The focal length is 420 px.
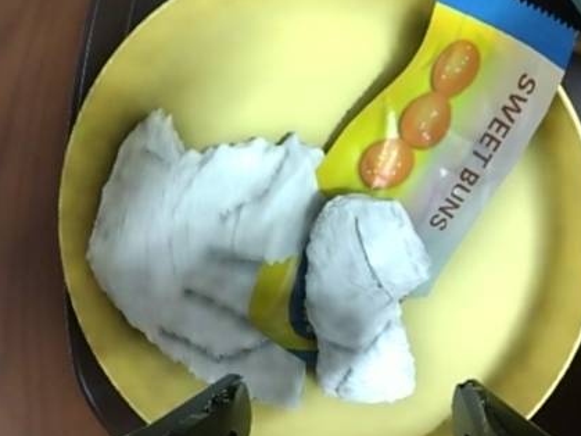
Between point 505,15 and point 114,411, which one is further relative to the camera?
point 114,411

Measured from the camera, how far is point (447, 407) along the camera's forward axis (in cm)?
13.4

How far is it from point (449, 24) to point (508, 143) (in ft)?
0.125

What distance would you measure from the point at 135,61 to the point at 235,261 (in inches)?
3.12

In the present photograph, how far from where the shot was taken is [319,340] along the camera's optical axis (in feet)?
0.433

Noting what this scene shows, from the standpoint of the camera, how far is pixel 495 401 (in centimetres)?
6.6

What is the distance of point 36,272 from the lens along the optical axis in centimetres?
19.1

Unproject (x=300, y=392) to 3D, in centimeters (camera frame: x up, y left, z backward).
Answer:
(-6.2, -0.2, -14.3)

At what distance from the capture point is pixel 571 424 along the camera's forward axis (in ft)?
0.411

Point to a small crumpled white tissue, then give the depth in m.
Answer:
[386, 250], 0.115 m

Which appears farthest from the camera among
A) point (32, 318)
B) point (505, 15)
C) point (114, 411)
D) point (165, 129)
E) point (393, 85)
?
point (32, 318)

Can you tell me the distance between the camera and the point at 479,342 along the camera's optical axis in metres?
0.129

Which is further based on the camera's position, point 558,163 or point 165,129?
point 165,129

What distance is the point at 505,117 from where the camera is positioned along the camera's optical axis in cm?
10.5

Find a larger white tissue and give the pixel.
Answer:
(169, 225)

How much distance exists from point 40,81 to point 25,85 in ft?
0.042

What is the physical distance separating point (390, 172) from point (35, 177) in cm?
16.8

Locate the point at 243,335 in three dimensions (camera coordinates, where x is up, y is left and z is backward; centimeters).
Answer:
(-4.0, 1.7, -14.0)

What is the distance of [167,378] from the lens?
0.530ft
